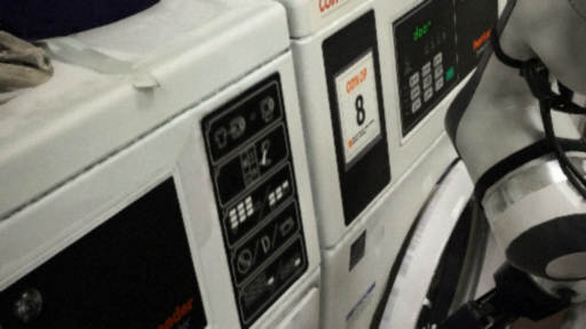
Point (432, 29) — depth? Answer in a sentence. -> The distance between the lens and point (432, 29) is 94.0 centimeters.
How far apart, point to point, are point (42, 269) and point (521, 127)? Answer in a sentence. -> The segment joining point (42, 269) and point (521, 127) has a length of 37.4 centimeters.
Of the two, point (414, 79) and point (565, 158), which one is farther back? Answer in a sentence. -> Between point (414, 79) and point (565, 158), the one lying at greater depth is point (414, 79).
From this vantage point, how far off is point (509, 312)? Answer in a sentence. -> From the viewpoint of this photo, point (509, 312) is 80.5 centimeters away.
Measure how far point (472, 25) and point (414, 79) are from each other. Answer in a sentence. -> In the real scene, point (472, 25) and point (414, 79) are separated by 18.7 centimeters, point to point.
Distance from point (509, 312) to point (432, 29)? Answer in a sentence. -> Measured point to point, point (432, 29) and point (509, 312) are 33.7 centimeters apart.
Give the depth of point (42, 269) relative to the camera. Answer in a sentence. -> Point (42, 269) lies at roughly 48.9 centimeters from the camera.
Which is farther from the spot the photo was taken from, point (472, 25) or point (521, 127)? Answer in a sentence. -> Looking at point (472, 25) and point (521, 127), the one further back is point (472, 25).
